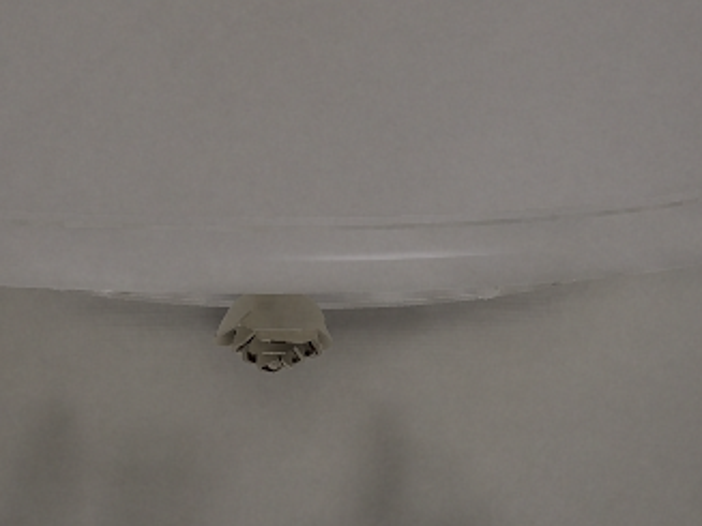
Which has the lower depth value, the spot at pixel (267, 335) or the spot at pixel (366, 305)?
[a] the spot at pixel (267, 335)
[b] the spot at pixel (366, 305)
-> a
Camera distance of the spot at pixel (329, 305)?
[a] 10.0 inches
[b] 16.2 inches
-> a
Is the spot at pixel (359, 299) more than 4.6 inches from where the picture was taken?
[a] Yes
[b] No
-> a
I'm wondering how far the spot at pixel (329, 305) is from the spot at pixel (366, 305).
-> 0.4 inches
